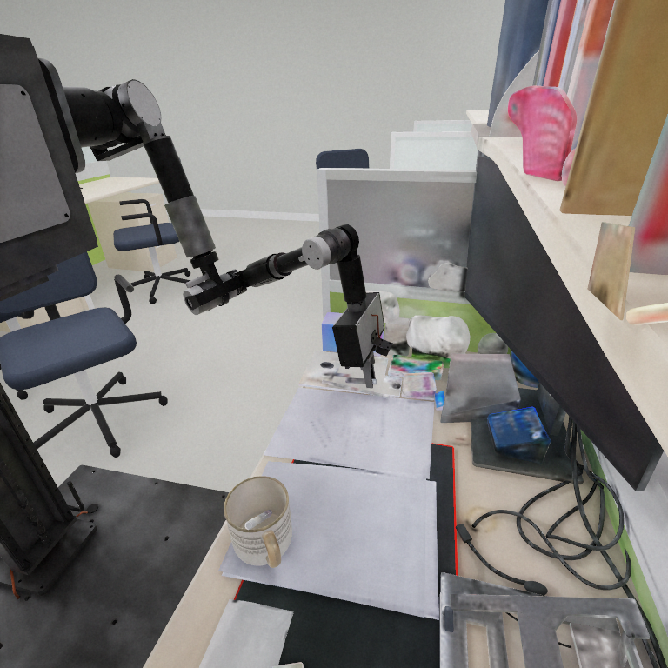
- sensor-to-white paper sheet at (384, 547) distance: 22.3 inches.
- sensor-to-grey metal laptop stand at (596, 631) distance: 18.5 inches.
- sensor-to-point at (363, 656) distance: 18.0 inches.
